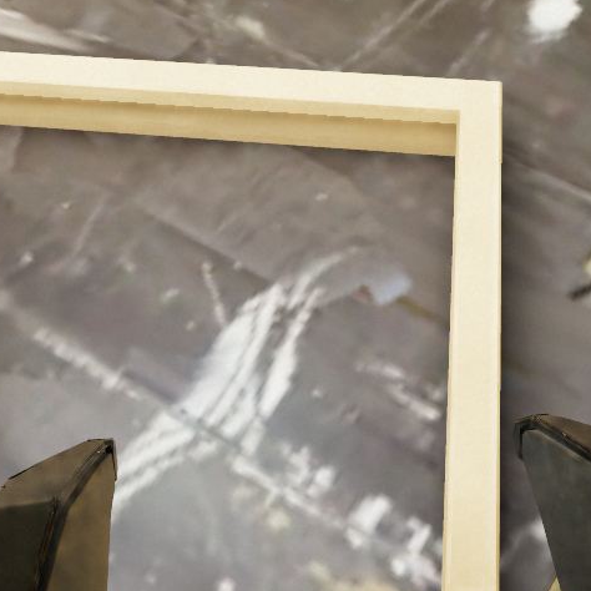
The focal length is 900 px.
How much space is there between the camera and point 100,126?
271mm

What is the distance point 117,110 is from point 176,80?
25mm

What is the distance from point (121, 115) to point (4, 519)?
0.675 feet

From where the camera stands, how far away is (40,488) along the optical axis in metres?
0.08

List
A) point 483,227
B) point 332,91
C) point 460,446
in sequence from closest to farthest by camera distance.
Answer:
point 460,446 < point 483,227 < point 332,91

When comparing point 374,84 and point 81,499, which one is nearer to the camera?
point 81,499

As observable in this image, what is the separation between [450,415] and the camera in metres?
0.20

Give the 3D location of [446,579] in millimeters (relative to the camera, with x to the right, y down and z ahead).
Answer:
(31, 58, 184)

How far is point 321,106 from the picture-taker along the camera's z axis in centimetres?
24.8

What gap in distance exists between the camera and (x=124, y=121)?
26.8 centimetres

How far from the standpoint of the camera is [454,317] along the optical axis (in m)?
0.21

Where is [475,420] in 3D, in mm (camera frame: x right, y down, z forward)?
(39, 27, 200)

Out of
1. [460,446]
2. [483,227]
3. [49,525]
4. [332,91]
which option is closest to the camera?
[49,525]

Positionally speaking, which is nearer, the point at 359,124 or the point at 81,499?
the point at 81,499

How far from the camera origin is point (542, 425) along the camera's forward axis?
102 mm

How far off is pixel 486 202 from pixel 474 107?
0.03 metres

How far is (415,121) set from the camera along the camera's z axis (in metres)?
0.26

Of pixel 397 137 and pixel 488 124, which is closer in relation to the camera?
pixel 488 124

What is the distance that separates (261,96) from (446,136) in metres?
0.05

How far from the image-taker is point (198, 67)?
0.823 ft

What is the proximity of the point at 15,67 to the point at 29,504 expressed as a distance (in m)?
0.20

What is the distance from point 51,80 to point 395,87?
0.09 metres

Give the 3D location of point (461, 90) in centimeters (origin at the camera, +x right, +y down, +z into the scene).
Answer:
(4.4, -5.4, 24.7)
